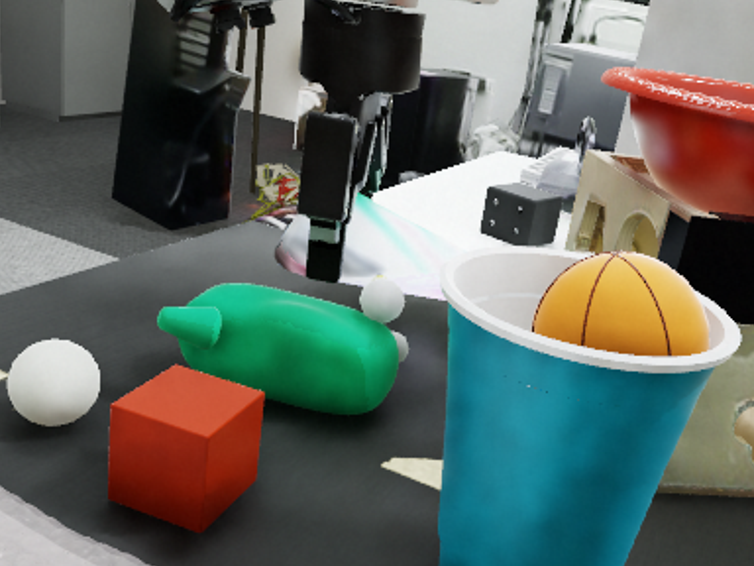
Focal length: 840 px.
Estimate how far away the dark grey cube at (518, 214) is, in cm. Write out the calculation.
Actual size: about 9.8 cm
Edge pixels: (483, 206), (557, 223)
Size in the image = sqrt((557 - 483)^2 + (223 - 206)^2) = 76 px
Depth = focal length * actual size / size in the image = 840 * 9.8 / 76 = 108.3 cm
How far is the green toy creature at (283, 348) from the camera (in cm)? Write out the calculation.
Actual size: about 11.5 cm
Edge pixels: (184, 355), (406, 341)
Size in the image = sqrt((406 - 184)^2 + (355 - 341)^2) = 222 px
Depth = focal length * actual size / size in the image = 840 * 11.5 / 222 = 43.5 cm
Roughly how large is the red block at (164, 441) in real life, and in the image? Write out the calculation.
Actual size: about 6.5 cm
Edge pixels: (110, 424), (256, 470)
Size in the image = sqrt((256 - 110)^2 + (470 - 424)^2) = 153 px
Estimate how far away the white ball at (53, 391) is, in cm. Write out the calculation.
Actual size: about 3.8 cm
Edge pixels: (53, 340), (53, 426)
Size in the image = 426 - 340 = 86 px
Depth = focal length * actual size / size in the image = 840 * 3.8 / 86 = 37.1 cm
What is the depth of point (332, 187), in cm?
47.3
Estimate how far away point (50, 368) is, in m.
0.365
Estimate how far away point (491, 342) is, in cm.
25.9
